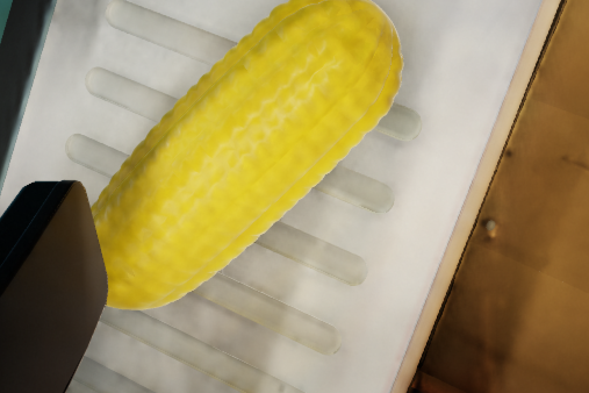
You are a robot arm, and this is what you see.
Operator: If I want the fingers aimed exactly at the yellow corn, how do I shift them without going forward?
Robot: 1.7 cm to the left, 0.2 cm up
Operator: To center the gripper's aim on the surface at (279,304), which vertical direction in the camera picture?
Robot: down
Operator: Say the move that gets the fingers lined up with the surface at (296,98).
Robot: 1.3 cm to the left, 0.2 cm up
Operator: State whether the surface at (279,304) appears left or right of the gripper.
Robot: left
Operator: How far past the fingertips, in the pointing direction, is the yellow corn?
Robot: 3.1 cm
